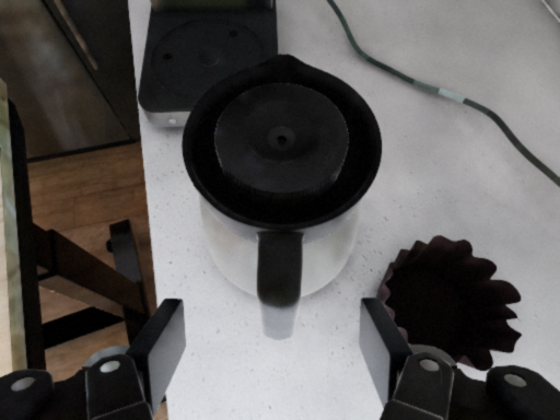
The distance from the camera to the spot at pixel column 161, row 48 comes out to 0.45 metres.
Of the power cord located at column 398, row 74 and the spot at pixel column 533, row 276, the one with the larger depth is the power cord located at column 398, row 74.
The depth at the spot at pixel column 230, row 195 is 0.23 metres.
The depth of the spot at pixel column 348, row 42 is 0.52 metres.
